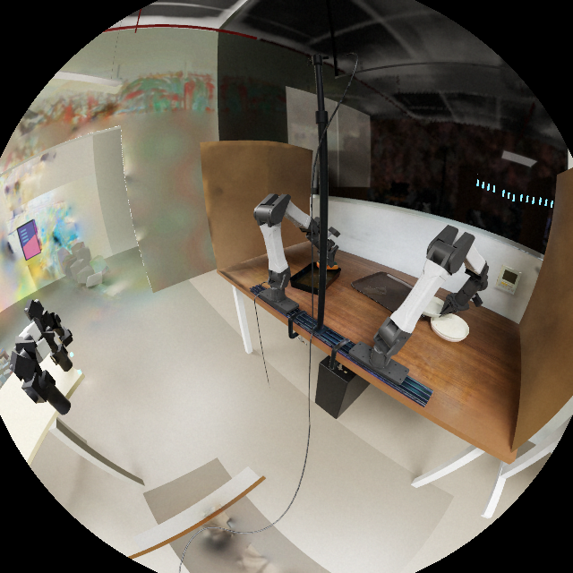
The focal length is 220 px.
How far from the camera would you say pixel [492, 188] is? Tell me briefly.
About 0.627 metres from the camera.

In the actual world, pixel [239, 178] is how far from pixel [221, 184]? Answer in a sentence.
That's roughly 0.121 metres.

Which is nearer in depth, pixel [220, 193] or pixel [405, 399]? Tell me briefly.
pixel [405, 399]

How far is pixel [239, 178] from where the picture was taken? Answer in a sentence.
The depth is 1.154 metres.

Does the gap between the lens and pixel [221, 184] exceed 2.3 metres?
no

